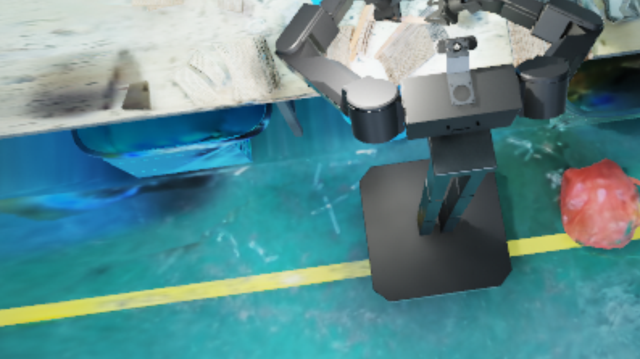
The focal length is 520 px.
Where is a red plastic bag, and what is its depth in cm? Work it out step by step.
Location: (616, 208)
Endpoints: (594, 164), (612, 247)
Size in the image = sqrt((612 - 594)^2 + (247 - 164)^2) = 85 px
Real size ≈ 38.9 cm
Depth = focal length * real size / size in the image = 520 * 38.9 / 85 = 238.0 cm
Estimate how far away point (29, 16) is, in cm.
176.4
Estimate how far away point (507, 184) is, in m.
2.593
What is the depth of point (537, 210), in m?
2.570
